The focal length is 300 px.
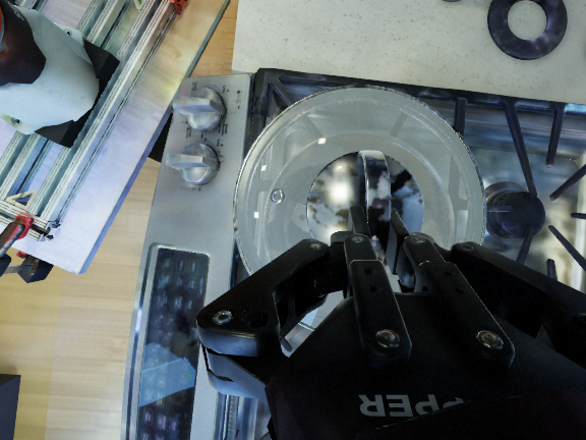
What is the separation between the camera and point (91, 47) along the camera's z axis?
1.732 feet

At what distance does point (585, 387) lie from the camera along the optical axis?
6.3cm

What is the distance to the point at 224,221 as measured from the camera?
1.255ft

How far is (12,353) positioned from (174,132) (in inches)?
59.81

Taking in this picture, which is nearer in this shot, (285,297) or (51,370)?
(285,297)

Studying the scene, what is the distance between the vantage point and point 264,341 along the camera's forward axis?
8.2cm

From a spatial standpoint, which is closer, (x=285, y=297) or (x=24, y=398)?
(x=285, y=297)

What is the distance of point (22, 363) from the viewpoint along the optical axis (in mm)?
1365

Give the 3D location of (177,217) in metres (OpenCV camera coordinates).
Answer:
(-0.148, -0.003, 0.412)

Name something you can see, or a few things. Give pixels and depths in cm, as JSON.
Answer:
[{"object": "range knob", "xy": [194, 171], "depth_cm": 38.3}]

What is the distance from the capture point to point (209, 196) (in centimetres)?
39.4

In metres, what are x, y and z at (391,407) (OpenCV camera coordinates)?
(0.022, 0.041, 0.063)

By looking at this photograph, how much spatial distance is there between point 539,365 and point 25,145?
717 millimetres

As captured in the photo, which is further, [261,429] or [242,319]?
[261,429]

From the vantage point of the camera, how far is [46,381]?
135.8 centimetres

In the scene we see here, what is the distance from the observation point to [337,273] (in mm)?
121

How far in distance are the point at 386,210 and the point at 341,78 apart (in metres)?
0.278
